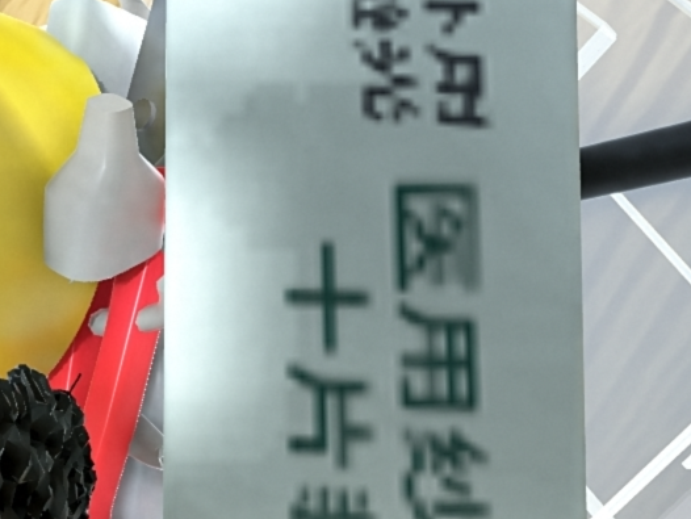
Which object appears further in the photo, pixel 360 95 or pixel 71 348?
pixel 71 348

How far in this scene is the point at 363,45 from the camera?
0.108 meters

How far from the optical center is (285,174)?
107 mm

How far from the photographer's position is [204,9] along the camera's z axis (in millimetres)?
110

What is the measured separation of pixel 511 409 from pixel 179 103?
0.175 ft

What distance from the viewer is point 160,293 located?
173 mm

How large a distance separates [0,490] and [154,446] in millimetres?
101

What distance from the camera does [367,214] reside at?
4.18 inches

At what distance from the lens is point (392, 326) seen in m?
0.105

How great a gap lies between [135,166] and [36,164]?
1.9 cm

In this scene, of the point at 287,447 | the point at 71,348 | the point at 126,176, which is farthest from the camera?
the point at 71,348

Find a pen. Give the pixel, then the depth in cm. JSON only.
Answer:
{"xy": [629, 154], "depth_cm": 15.5}

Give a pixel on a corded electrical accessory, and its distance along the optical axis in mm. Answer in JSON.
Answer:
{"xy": [100, 243], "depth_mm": 167}

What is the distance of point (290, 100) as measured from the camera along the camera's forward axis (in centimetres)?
10.8

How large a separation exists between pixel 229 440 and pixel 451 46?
0.176 ft

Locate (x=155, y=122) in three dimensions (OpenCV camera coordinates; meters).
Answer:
(-0.040, -0.029, 0.194)

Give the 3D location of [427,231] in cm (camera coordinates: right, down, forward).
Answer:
(1.0, -0.3, 10.6)

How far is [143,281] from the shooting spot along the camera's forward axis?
0.604 feet
